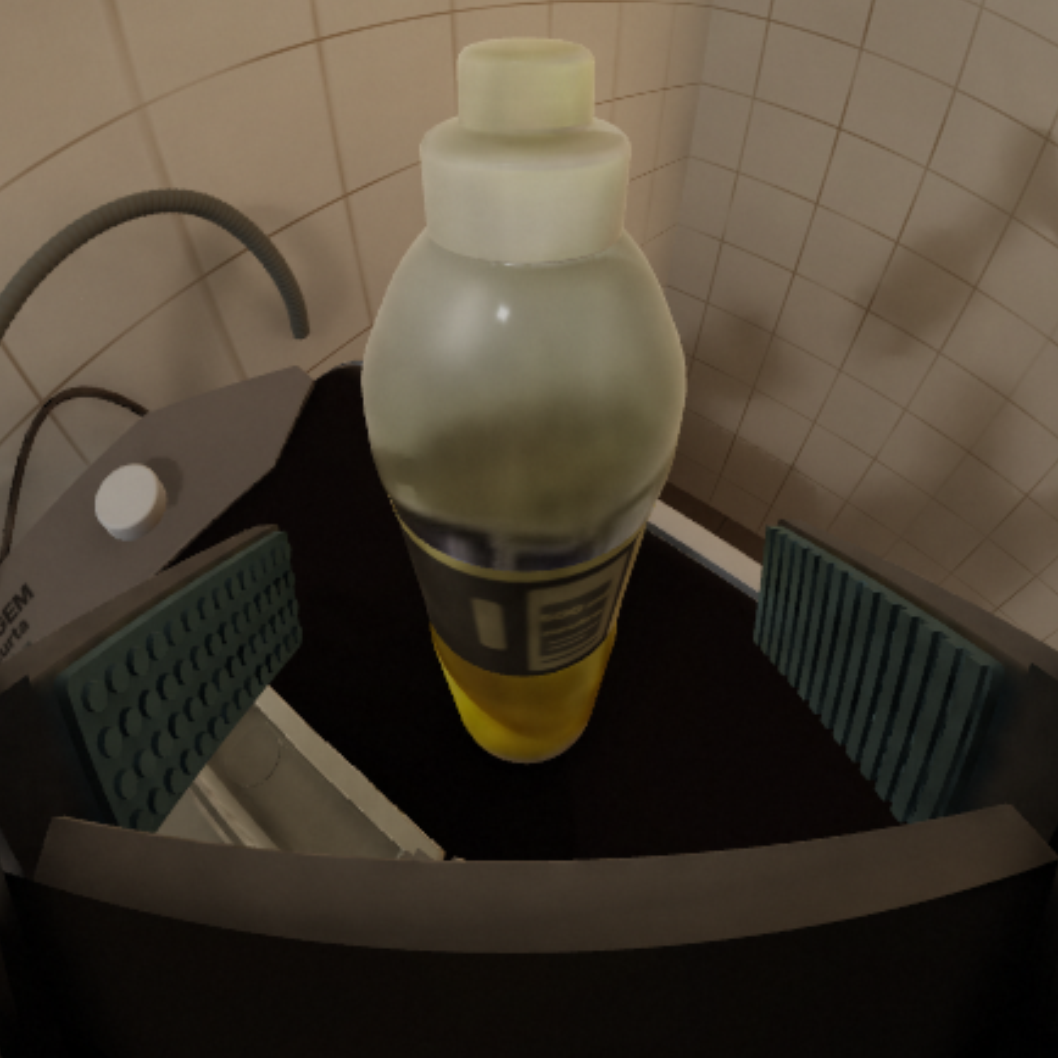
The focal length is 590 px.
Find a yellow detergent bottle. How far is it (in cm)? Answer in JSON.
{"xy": [542, 415], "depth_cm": 7.8}
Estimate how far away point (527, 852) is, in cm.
23.4
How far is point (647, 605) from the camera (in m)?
0.287
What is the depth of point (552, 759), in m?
0.252
